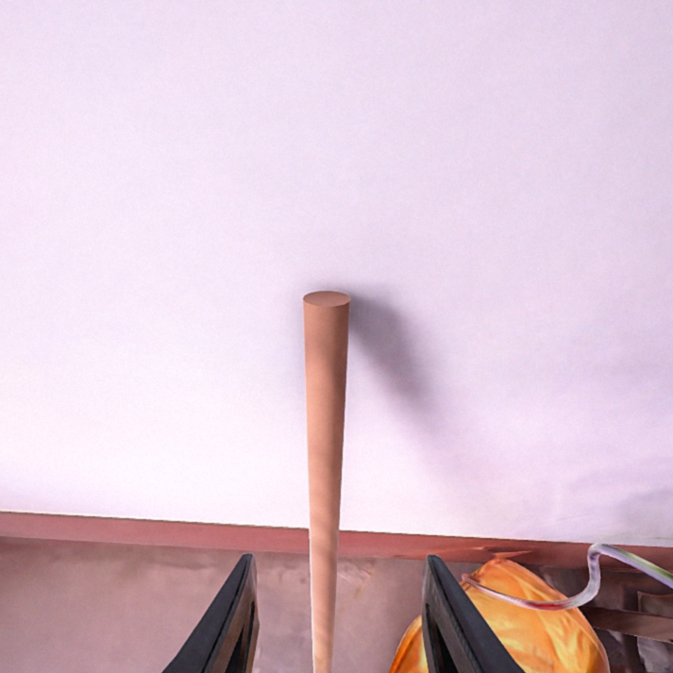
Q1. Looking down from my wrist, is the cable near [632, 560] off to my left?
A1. No

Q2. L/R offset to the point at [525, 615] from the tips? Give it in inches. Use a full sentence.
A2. The TCP must translate sideways to align with the point at [525, 615], by 9.0 in right.

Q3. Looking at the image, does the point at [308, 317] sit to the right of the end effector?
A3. No

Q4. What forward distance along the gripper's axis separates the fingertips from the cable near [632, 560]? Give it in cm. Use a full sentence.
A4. Along the tool axis, the cable near [632, 560] sits beyond the tool tip by 6.2 cm.

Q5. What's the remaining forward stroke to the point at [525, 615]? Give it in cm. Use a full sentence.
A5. Looking down the gripper's axis, the fingertips are behind the point at [525, 615] by 15.2 cm.

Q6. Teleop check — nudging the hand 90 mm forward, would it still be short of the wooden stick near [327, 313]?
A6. No

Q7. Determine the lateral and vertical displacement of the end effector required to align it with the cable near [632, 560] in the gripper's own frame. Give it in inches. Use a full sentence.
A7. In the gripper's own frame, pointing the fingers straight at the cable near [632, 560] calls for a shift of 7.2 in right and 3.5 in down.

